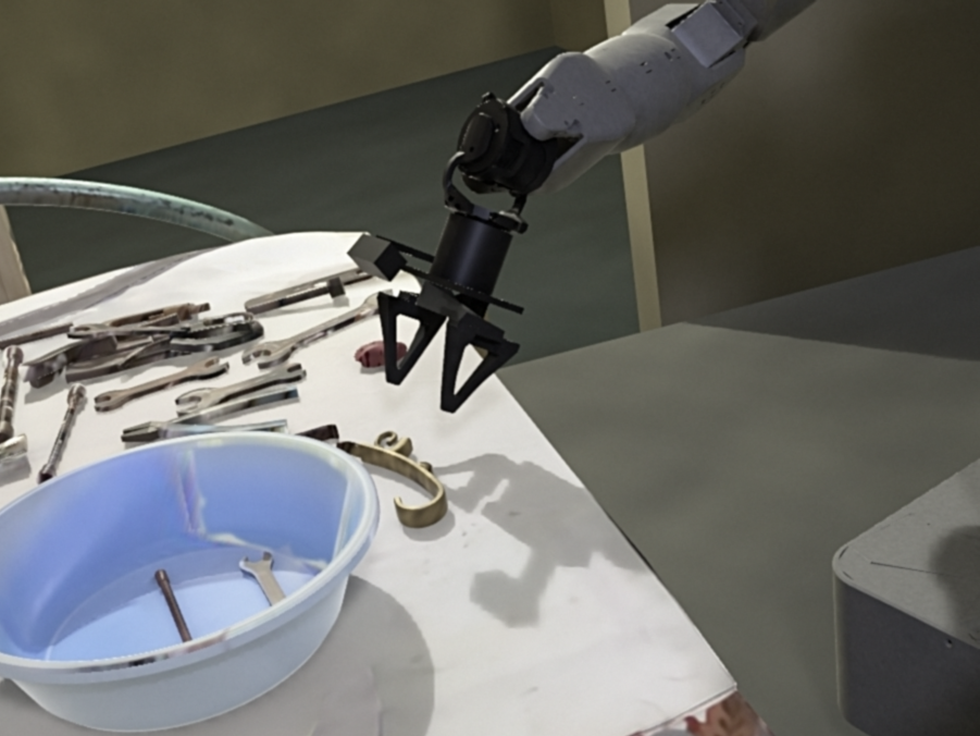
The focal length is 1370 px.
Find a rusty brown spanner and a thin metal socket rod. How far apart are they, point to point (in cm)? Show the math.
Rusty brown spanner: at (200, 372), depth ≈ 141.3 cm
Thin metal socket rod: at (77, 392), depth ≈ 140.2 cm
Offset across the image ≈ 12.6 cm
Depth offset = 141.3 − 140.2 = 1.1 cm
Total distance = √(offset across the image² + depth offset²) = √(12.6² + 1.1²) = 12.6 cm
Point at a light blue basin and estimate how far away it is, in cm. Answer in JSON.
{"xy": [16, 601], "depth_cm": 103.0}
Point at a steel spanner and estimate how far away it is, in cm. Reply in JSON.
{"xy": [258, 384], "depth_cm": 136.3}
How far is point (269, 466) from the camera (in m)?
1.097
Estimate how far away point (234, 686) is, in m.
0.900
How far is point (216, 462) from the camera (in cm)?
111.3
